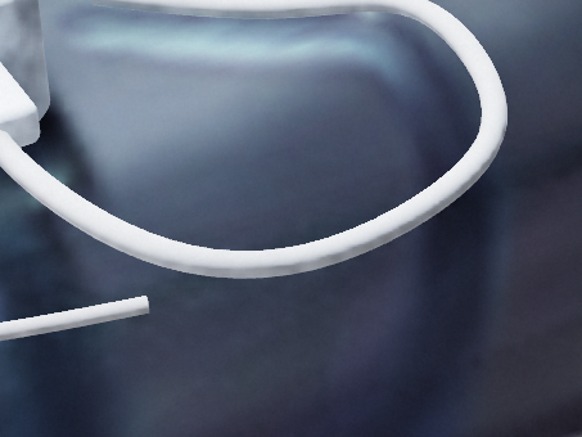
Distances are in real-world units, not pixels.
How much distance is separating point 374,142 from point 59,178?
0.058 meters

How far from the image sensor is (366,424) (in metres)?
0.373

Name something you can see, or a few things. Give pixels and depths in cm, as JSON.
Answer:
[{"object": "white charging cable", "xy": [461, 39], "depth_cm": 33.4}]

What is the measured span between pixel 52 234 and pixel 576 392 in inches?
4.90

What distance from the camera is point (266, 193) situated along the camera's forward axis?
34.1 cm

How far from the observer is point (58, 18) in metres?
0.360

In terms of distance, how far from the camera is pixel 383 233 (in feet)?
0.965

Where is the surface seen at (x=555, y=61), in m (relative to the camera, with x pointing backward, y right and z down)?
(-0.363, 0.049, -0.029)

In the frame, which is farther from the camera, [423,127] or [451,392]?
[451,392]

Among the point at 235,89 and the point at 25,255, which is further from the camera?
the point at 235,89

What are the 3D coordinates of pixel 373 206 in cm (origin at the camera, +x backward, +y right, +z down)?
(-34.7, 1.5, -0.2)

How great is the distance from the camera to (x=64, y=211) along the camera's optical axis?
0.942ft

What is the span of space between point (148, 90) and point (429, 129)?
0.052 meters

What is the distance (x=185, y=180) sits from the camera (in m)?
0.337

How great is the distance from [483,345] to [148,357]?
0.073 meters

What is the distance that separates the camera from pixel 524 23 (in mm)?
366

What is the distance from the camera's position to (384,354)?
36.4 centimetres

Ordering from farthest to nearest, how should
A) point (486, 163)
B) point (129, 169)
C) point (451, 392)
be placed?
point (451, 392) → point (129, 169) → point (486, 163)
